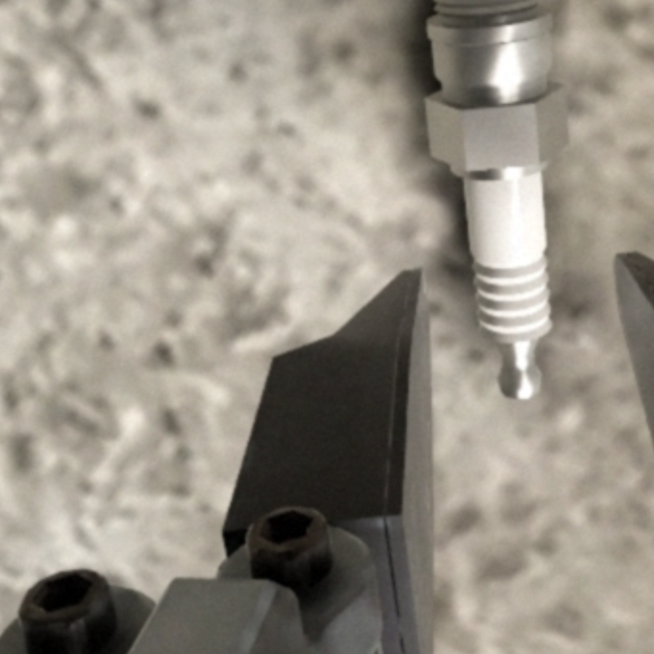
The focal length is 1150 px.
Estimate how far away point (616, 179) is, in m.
0.163
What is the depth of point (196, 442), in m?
0.175
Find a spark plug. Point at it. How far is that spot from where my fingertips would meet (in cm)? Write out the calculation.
Where the fingertips would meet: pixel (520, 281), depth ≈ 13.8 cm
Spark plug: pixel (495, 148), depth ≈ 14.4 cm
Ahead = object depth - fingertip depth = 14.4 - 13.8 = 0.6 cm
Right of the fingertips ≈ -0.3 cm
Down from the fingertips ≈ -1.6 cm
Total distance = sqrt(ahead^2 + right^2 + down^2) = sqrt(0.6^2 + (-0.3)^2 + (-1.6)^2) = 1.7 cm
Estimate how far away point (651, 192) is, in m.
0.164
